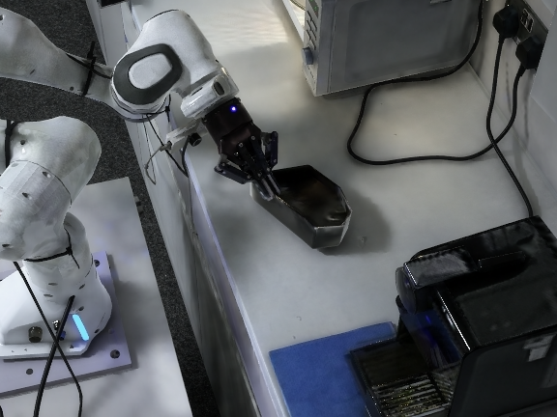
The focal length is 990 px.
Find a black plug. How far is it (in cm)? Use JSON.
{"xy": [505, 23], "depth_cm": 164.7}
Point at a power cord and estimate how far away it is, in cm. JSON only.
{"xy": [489, 135], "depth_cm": 171.2}
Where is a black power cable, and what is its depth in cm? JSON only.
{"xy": [438, 157], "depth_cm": 173.0}
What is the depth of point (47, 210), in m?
1.410
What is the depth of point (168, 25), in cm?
159.1
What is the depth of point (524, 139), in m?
1.733
